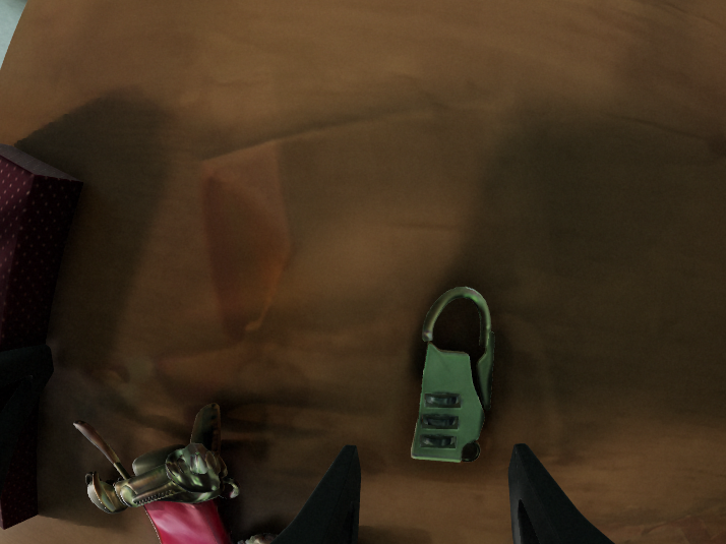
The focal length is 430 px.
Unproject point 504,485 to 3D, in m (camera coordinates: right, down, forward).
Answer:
(0.048, 0.076, 0.134)

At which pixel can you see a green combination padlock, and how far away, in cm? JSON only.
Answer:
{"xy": [441, 384], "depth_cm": 12.7}

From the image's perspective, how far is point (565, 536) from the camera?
0.211 ft

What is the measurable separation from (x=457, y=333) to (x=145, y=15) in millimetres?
186

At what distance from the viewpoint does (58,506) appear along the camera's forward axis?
0.165 meters

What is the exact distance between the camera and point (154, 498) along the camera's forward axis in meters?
0.125

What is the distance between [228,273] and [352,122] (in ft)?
0.219

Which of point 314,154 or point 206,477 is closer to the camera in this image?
point 206,477

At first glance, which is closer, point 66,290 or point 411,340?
point 411,340

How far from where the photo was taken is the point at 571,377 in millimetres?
130

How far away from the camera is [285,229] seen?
0.472ft

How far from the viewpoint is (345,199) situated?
0.141 m

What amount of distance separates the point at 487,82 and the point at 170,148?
11.8cm

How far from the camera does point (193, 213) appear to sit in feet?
0.488

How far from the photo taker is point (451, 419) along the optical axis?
126 millimetres

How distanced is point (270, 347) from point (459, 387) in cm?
6.4

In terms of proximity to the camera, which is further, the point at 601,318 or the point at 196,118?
the point at 196,118

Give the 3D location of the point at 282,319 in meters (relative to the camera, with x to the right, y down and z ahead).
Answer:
(-0.027, 0.016, 0.144)
